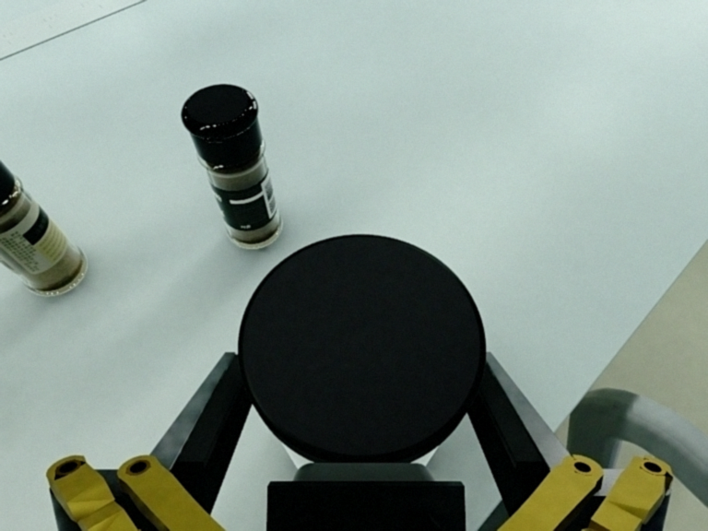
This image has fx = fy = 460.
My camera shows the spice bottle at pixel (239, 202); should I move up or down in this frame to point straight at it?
Up

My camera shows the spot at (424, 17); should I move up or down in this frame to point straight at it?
Up

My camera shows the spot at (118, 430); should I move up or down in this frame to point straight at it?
Down

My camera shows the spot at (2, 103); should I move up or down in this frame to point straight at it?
Up

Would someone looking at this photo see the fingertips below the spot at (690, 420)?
No

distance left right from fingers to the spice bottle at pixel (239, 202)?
2.8in left

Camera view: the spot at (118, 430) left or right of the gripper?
Left

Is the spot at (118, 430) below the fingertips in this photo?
Yes

